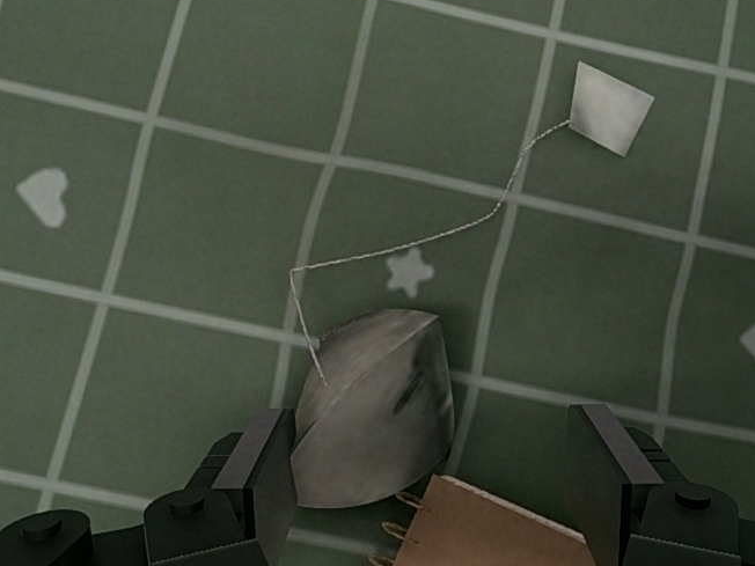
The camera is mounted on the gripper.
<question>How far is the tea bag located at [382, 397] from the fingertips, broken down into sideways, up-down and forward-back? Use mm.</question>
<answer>10 to the left, 9 up, 8 forward</answer>
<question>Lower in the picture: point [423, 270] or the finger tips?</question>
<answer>the finger tips</answer>
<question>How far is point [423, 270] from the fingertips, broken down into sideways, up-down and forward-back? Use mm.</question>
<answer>1 to the left, 30 up, 45 forward</answer>
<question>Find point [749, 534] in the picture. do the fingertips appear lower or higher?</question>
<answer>higher</answer>
